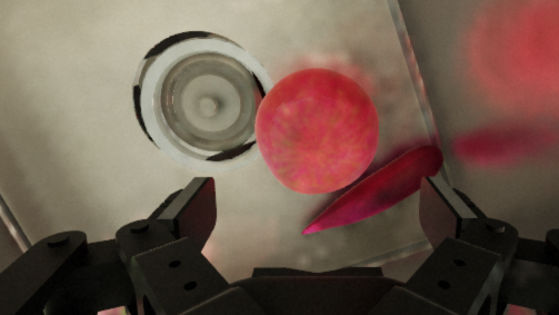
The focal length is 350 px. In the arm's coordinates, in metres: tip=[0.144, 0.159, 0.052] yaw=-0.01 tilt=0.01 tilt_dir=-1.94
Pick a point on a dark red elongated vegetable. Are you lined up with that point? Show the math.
Dark red elongated vegetable: pixel (385, 190)
Where the gripper would land: (318, 149)
Offset right in the image ≈ 0.050 m
Offset up in the image ≈ -0.048 m
Image right, in the arm's axes = (cos(yaw), sin(yaw)) = (cos(-0.01), sin(-0.01)) = (1.000, -0.010)
Image up, in the arm's axes = (-sin(yaw), cos(yaw)) = (0.010, 1.000)
Move = offset right · image right + offset up · image up = 0.050 · (1.000, -0.010) + (-0.048) · (0.010, 1.000) = (0.050, -0.049) m
Target = tip + move = (0.144, 0.159) + (0.050, -0.049) = (0.194, 0.110) m
Distance to move = √(0.050² + (-0.049)²) = 0.070 m
Lined up (within 0.02 m)? 0.070 ≥ 0.02, so no
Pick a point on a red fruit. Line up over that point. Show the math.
Red fruit: pixel (295, 124)
Where the gripper would land: (318, 149)
Offset right in the image ≈ -0.014 m
Offset up in the image ≈ 0.015 m
Image right, in the arm's axes = (cos(yaw), sin(yaw)) = (cos(-0.01), sin(-0.01)) = (1.000, -0.010)
Image up, in the arm's axes = (-sin(yaw), cos(yaw)) = (0.010, 1.000)
Move = offset right · image right + offset up · image up = -0.014 · (1.000, -0.010) + 0.015 · (0.010, 1.000) = (-0.014, 0.015) m
Target = tip + move = (0.144, 0.159) + (-0.014, 0.015) = (0.130, 0.174) m
Distance to move = √((-0.014)² + 0.015²) = 0.021 m
Already lined up (within 0.02 m)? 0.021 ≥ 0.02, so no
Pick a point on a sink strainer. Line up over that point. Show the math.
Sink strainer: pixel (206, 110)
Where the gripper would land: (318, 149)
Offset right in the image ≈ -0.087 m
Offset up in the image ≈ 0.010 m
Image right, in the arm's axes = (cos(yaw), sin(yaw)) = (cos(-0.01), sin(-0.01)) = (1.000, -0.010)
Image up, in the arm's axes = (-sin(yaw), cos(yaw)) = (0.010, 1.000)
Move = offset right · image right + offset up · image up = -0.087 · (1.000, -0.010) + 0.010 · (0.010, 1.000) = (-0.087, 0.011) m
Target = tip + move = (0.144, 0.159) + (-0.087, 0.011) = (0.057, 0.170) m
Distance to move = √((-0.087)² + 0.011²) = 0.088 m
Already lined up (within 0.02 m)? 0.088 ≥ 0.02, so no
